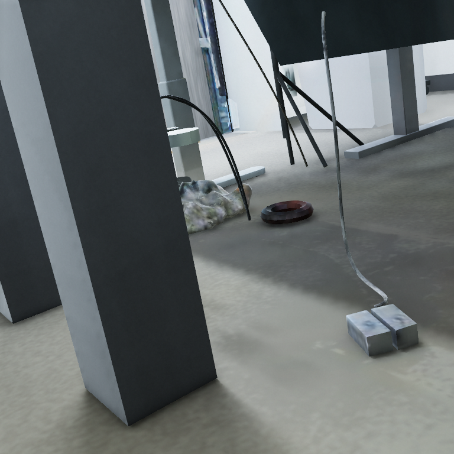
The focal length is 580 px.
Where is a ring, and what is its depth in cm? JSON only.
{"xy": [289, 213], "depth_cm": 143.9}
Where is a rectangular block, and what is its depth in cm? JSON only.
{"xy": [374, 341], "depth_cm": 78.7}
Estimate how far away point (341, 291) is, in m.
1.01
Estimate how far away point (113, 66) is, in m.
0.66
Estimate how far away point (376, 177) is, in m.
1.76
